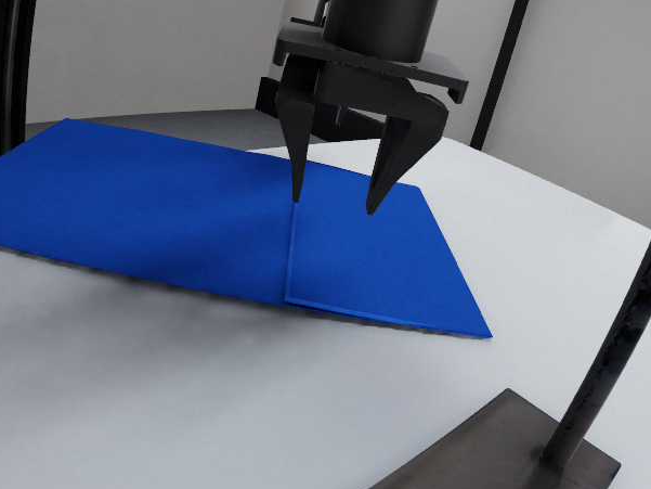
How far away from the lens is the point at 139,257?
340mm

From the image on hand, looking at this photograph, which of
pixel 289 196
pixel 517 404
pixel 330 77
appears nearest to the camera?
pixel 330 77

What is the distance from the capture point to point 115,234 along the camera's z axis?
358mm

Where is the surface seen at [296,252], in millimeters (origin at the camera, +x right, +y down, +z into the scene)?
(-23, 6, 395)

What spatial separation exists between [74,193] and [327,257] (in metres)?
0.222

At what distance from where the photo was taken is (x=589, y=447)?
0.244 metres

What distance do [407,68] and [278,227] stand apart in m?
0.217

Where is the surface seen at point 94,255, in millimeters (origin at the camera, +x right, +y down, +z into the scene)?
(-159, 8, 328)

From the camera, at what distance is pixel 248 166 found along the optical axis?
545mm

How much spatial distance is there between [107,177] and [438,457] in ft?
1.217

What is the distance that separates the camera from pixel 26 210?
355 mm

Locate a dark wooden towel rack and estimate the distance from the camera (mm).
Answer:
(491,474), 220 mm

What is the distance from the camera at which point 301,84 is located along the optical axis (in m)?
0.266

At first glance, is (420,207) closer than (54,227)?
No

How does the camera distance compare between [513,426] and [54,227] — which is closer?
[513,426]

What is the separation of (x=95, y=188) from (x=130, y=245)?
103mm

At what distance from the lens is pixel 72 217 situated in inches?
14.34

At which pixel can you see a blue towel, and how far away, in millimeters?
[11, 203], 359 millimeters

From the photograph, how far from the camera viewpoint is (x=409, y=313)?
0.352 metres
